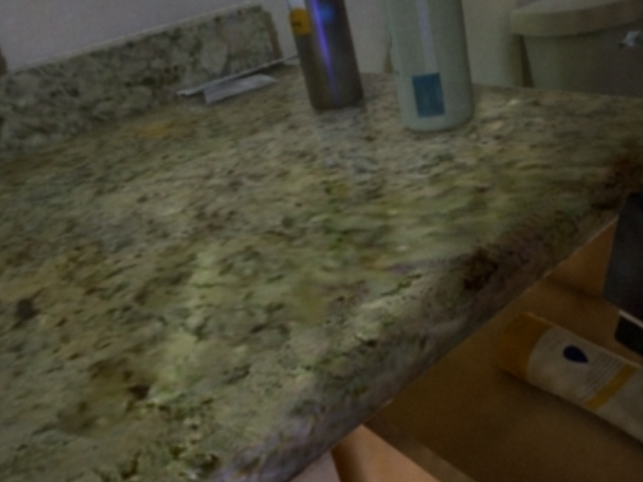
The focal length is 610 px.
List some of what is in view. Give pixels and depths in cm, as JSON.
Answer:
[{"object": "plastic bottle", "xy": [413, 42], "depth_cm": 42.9}, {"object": "toilet tank lid", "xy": [571, 15], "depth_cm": 94.2}]

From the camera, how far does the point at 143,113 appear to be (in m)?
0.723

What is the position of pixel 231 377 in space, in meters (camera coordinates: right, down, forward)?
(-0.037, 0.057, 0.263)

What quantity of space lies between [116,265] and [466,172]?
222mm

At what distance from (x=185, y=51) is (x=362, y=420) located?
59.4 centimetres

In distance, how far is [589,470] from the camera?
1.099 feet

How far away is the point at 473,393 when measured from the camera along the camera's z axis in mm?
410

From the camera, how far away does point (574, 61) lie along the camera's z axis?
99.8cm

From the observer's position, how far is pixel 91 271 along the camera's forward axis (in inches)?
15.18

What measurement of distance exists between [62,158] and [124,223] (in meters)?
0.226

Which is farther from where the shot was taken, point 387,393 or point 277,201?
point 277,201

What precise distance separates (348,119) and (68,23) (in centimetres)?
35.0

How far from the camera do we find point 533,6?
40.67 inches

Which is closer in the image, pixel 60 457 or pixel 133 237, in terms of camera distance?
pixel 60 457

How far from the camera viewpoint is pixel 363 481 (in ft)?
1.150

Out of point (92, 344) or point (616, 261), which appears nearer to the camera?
point (616, 261)

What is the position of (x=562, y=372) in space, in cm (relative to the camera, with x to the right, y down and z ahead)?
(15.3, 8.4, 37.5)

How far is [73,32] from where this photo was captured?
69.2cm
